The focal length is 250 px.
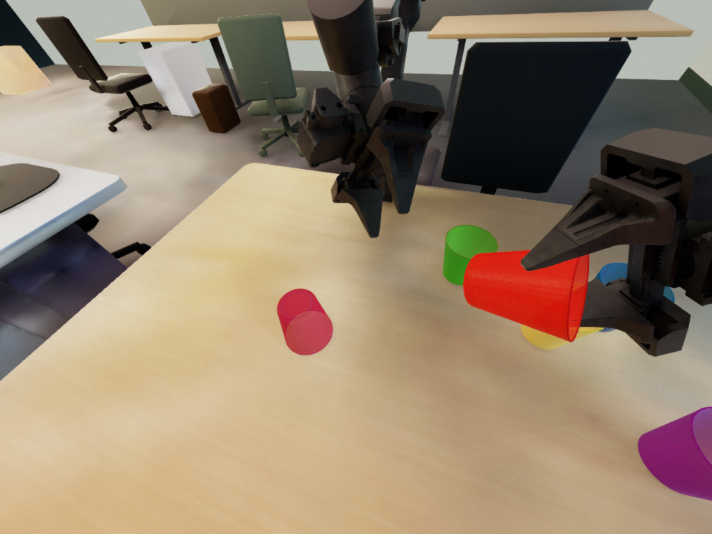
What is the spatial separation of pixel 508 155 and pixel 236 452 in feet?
3.800

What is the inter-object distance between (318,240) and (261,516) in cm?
41.6

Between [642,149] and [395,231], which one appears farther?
[395,231]

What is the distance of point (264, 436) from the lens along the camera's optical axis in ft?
1.041

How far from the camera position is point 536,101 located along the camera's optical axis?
0.811m

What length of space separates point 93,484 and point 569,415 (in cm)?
57.2

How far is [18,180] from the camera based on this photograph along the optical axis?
0.736 meters

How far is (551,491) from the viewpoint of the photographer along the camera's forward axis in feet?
0.884

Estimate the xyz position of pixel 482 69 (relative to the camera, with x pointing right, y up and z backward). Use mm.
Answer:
(396, 621, -799)

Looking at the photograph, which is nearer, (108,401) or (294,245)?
(108,401)

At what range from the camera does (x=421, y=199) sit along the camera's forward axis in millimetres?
603

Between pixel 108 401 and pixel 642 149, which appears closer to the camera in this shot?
pixel 642 149

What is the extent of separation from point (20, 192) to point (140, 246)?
942mm

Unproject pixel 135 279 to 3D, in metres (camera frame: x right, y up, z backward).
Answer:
(-0.431, -0.024, -0.498)

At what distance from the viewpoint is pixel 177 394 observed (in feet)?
1.167

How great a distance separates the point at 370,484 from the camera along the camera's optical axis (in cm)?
28.2

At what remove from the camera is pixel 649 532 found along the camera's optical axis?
247 millimetres

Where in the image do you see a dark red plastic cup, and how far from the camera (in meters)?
(302, 332), 0.340 meters
